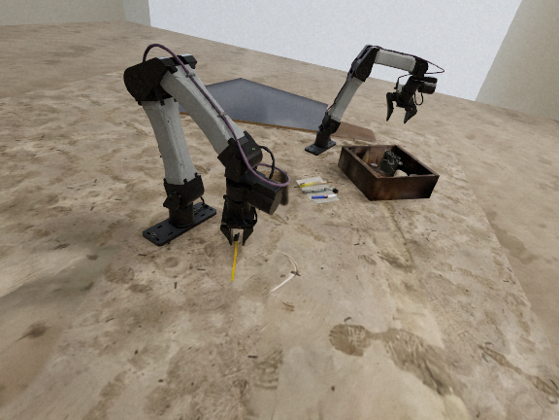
### Camera-to-point at (195,100) range in millimeters? Number only.
637

### How big is the depth gap between the brown open box at (398,190) and the point at (168,129) in millimeters? Number only.
400

### Figure out whether the point at (152,235) or the point at (375,52) is nearer the camera.
point at (152,235)

